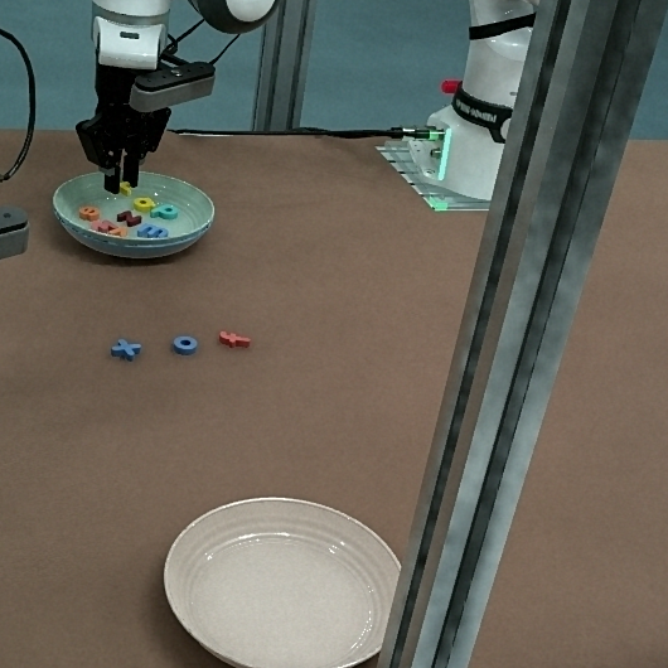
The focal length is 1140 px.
Which one is more in the foreground, the spot at column 411, row 190 or the plate at column 261, row 561?
Answer:
Depth-wise, of the spot at column 411, row 190 and the plate at column 261, row 561, the nearer is the plate at column 261, row 561.
Give the depth of the spot at column 38, row 373 relative to the camera. Report lengths in m.
Answer:
The distance between the lens and the spot at column 38, row 373 is 1.16 metres.
Give me the depth of the spot at column 114, row 20. Report lengths in m.
Answer:
The depth of the spot at column 114, row 20 is 1.28 metres.
